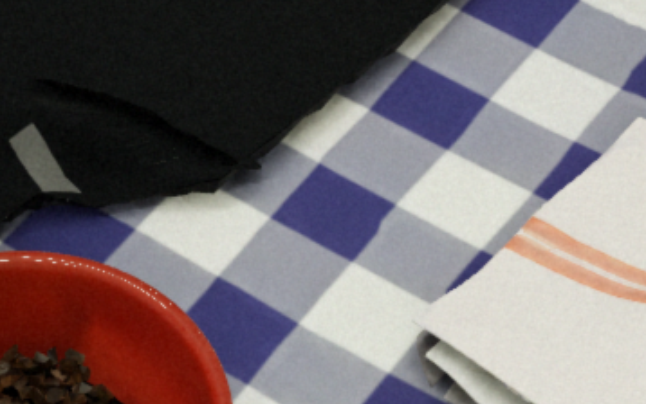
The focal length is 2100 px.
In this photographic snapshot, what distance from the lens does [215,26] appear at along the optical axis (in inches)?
38.00

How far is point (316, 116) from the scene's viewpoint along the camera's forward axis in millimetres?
966

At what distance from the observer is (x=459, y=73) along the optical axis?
0.989 m

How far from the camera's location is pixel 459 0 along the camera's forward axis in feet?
3.351

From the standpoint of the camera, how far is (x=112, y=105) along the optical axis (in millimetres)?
934

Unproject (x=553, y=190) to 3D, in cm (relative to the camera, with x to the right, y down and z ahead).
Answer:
(10.3, -0.5, 94.5)

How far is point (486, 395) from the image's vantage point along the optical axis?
0.854m

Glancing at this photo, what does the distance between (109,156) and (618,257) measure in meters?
0.225

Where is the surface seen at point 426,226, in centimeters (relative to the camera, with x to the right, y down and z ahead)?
(4.6, 1.1, 92.6)

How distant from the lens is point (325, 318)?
2.918ft

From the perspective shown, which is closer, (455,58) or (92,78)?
(92,78)

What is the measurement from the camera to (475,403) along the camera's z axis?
86.2 centimetres

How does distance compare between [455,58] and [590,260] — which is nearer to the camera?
[590,260]

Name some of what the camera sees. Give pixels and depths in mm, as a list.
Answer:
- white towel [636, 255]: 897 mm

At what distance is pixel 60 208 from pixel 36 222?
1.3 centimetres

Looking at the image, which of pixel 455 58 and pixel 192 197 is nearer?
pixel 192 197

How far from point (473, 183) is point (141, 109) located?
15.2cm

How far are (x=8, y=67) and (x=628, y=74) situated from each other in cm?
29.1
